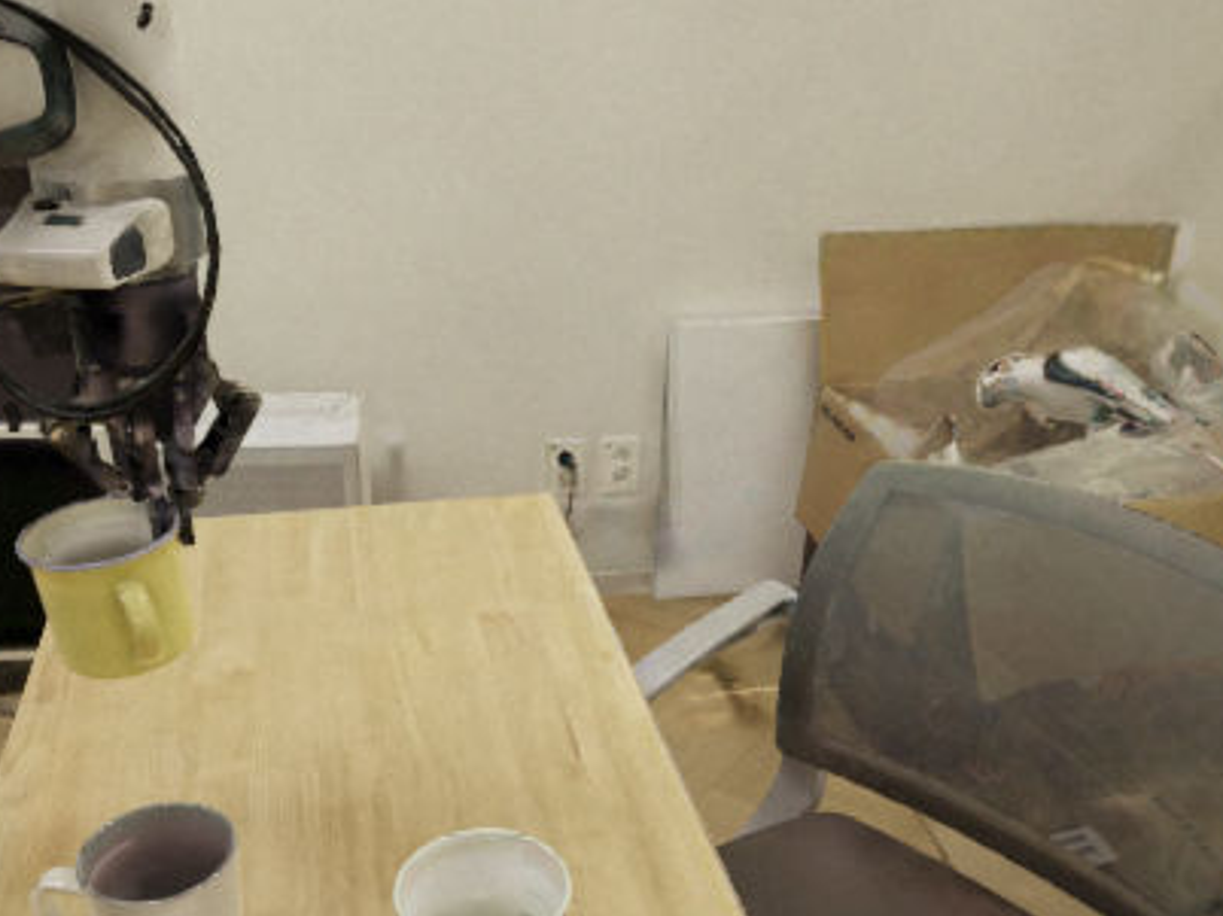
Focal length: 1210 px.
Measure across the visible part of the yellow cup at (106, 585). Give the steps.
Physical size ~ 12.2 cm
Edge pixels: (92, 499), (121, 678)
Size in the image = sqrt((121 - 92)**2 + (678 - 499)**2) = 181 px
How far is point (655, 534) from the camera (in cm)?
249.7
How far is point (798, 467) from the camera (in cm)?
245.6
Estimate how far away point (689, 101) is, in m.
2.110
